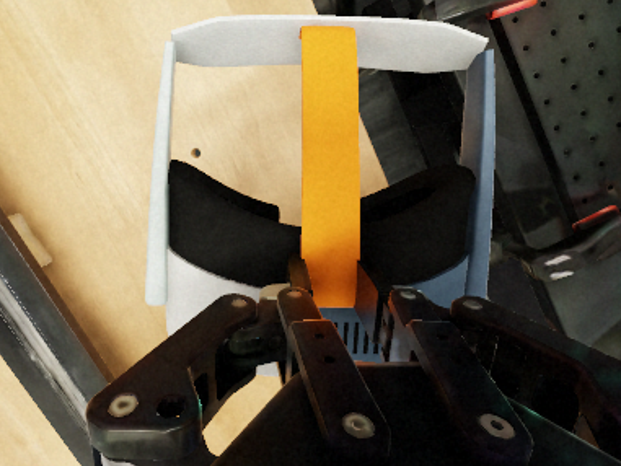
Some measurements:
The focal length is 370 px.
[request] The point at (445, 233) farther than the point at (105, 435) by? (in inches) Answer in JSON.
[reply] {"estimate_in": 4.6}
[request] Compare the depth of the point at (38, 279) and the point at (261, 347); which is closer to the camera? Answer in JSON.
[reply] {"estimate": "point at (261, 347)"}
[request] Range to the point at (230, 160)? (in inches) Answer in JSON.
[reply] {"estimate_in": 13.4}
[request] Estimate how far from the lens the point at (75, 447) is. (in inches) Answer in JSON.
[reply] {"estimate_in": 12.4}
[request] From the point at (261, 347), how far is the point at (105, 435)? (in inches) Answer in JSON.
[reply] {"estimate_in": 2.2}
